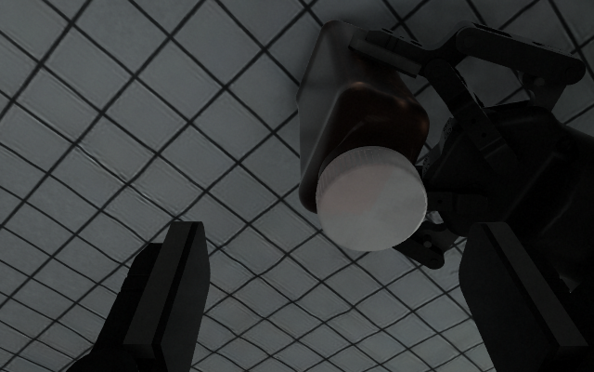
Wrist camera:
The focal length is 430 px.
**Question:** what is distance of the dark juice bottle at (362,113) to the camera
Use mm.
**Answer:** 168 mm

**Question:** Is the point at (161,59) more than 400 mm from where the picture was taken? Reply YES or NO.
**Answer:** NO

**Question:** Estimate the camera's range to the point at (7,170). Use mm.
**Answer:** 333 mm

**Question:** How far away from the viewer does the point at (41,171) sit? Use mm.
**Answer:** 335 mm

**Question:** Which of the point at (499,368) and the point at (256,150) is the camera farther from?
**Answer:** The point at (256,150)

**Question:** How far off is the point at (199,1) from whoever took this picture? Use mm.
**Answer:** 268 mm

